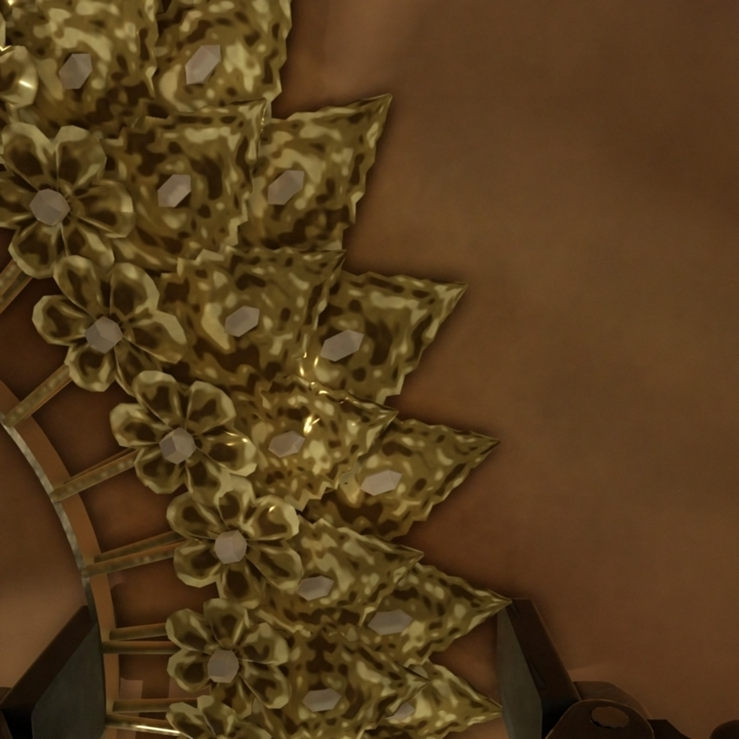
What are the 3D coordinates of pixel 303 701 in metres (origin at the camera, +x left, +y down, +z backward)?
(0.012, 0.060, -0.136)

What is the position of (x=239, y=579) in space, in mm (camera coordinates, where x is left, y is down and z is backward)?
(22, 36, -130)

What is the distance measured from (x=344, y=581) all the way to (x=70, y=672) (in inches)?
1.89

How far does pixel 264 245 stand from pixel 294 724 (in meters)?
0.087

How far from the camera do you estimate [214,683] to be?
13.5cm

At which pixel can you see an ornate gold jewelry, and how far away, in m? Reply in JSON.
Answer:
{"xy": [265, 205], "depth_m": 0.131}

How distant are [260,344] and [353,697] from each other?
6.6cm

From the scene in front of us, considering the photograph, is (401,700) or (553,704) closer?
(553,704)

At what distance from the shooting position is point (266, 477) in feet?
0.447

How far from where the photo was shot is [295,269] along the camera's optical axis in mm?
124

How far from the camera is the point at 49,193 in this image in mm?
116

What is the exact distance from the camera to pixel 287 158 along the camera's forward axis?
5.14 inches

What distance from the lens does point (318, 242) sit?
0.436 feet

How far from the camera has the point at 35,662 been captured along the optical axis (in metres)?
0.126

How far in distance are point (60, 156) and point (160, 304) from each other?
27mm

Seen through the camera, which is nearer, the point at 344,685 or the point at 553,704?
the point at 553,704

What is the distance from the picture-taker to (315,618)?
0.137 m
